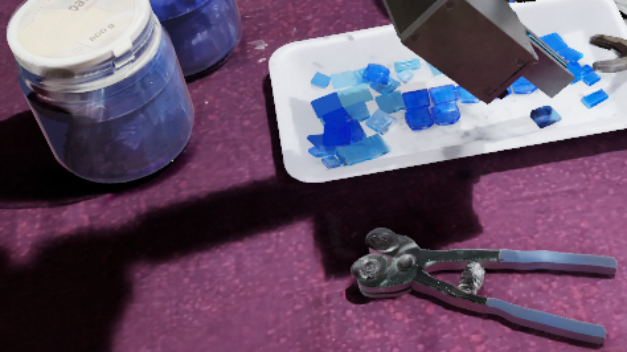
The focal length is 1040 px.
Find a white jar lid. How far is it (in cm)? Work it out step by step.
Position in the image: (87, 20)
Edges: (9, 44), (152, 8)
Size in pixels = sqrt((152 - 9)**2 + (44 - 8)**2) = 147 px
Real size ~ 9.8 cm
Distance = focal length * real size / size in pixels = 1040 * 9.8 / 147 = 69.3 cm
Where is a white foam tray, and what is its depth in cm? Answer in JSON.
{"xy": [290, 101], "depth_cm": 79.0}
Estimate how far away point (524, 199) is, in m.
0.73
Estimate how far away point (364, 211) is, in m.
0.74
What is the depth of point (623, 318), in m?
0.67
